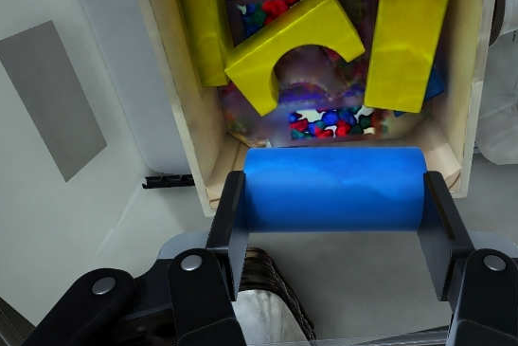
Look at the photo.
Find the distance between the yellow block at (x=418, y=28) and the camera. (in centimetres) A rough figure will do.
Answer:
18cm
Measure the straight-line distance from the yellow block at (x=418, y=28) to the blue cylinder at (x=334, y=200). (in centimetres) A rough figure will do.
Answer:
10cm
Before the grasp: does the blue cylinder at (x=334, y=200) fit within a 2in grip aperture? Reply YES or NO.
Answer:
YES
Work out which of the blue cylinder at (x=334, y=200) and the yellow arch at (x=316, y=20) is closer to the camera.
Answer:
The blue cylinder
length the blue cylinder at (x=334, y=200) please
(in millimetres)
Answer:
57mm
